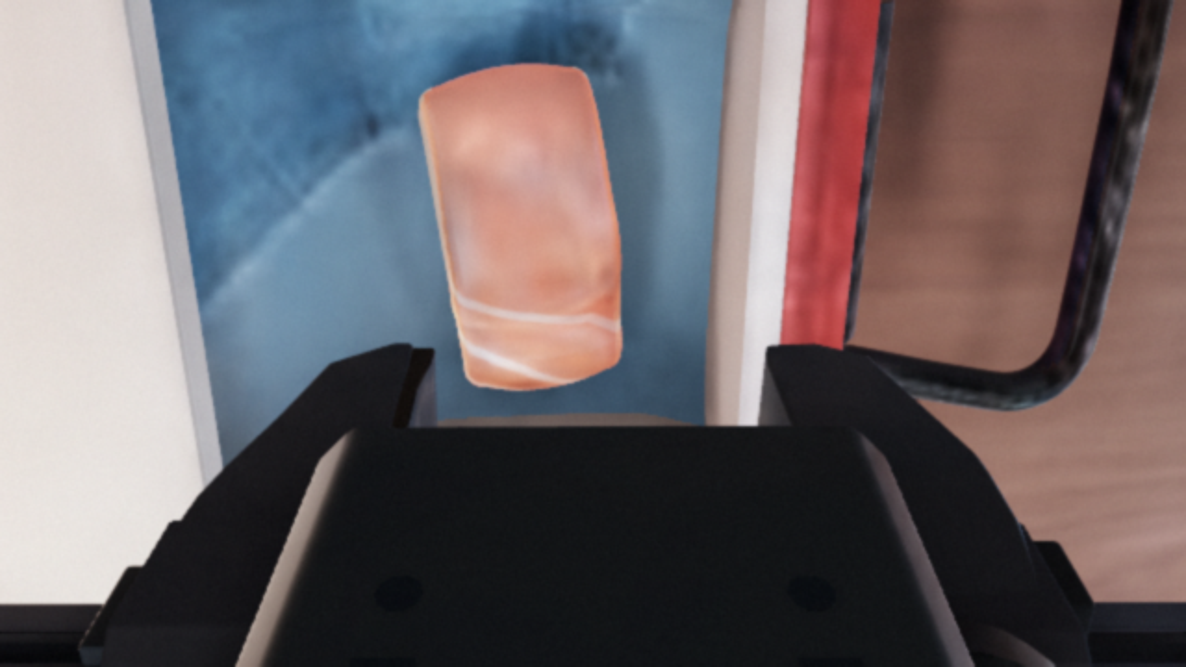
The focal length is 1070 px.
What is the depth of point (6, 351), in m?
0.14
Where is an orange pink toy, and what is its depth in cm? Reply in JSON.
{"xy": [499, 267], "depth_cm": 17.0}
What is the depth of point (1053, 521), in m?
0.27
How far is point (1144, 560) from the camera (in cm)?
27.4
